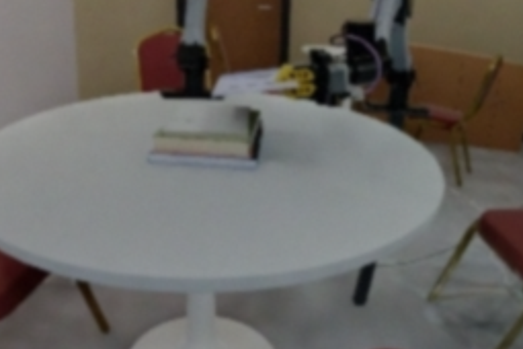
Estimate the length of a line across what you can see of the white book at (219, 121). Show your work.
Real size ~ 14.7 cm
Edges: (170, 121), (248, 121)
Size in pixels = 248 - 170 = 78 px
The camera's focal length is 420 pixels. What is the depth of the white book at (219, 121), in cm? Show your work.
Distance from the camera = focal length * real size / size in pixels = 420 * 14.7 / 78 = 79.2 cm
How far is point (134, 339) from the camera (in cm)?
130.1
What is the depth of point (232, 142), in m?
0.687
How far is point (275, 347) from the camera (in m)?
1.273
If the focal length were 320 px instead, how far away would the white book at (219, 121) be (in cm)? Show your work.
Distance from the camera = focal length * real size / size in pixels = 320 * 14.7 / 78 = 60.3 cm
